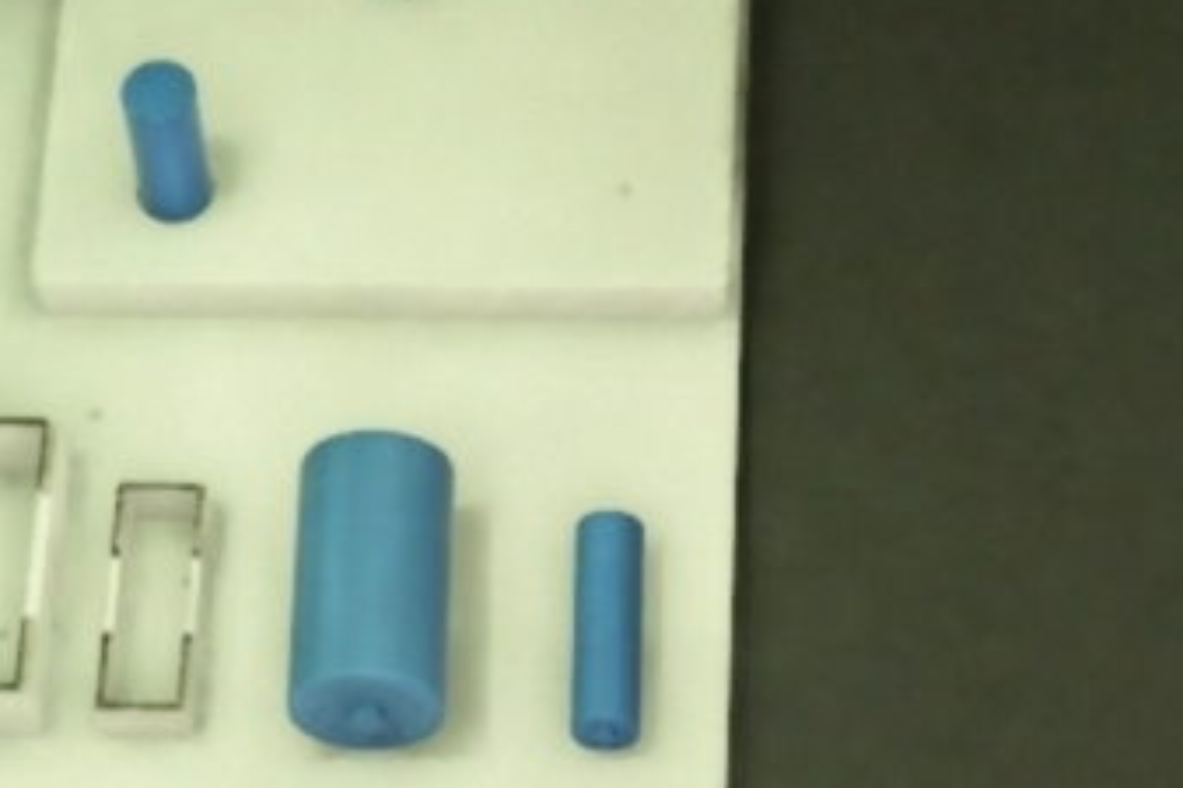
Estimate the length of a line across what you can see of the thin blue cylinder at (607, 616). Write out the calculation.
True size ≈ 5.2 cm
Opposite edges: (604, 749), (610, 511)
Size in the image = √((610 - 604)² + (749 - 511)²) = 238 px
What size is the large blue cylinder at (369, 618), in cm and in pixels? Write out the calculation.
True size ≈ 6.5 cm
Opposite edges: (365, 749), (377, 430)
Size in the image = √((377 - 365)² + (749 - 430)²) = 319 px
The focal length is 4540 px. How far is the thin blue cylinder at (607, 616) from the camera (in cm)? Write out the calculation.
Depth = focal length × true size / size in the image = 4540 × 5.2 / 238 = 99.2 cm
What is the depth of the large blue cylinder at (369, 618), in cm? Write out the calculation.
Depth = focal length × true size / size in the image = 4540 × 6.5 / 319 = 92.5 cm
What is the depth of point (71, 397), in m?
0.983
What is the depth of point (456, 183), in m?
0.980
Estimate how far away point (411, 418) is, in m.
0.970
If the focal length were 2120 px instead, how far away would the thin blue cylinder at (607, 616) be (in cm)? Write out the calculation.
Depth = focal length × true size / size in the image = 2120 × 5.2 / 238 = 46.3 cm
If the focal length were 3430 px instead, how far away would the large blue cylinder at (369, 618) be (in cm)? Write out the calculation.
Depth = focal length × true size / size in the image = 3430 × 6.5 / 319 = 69.9 cm
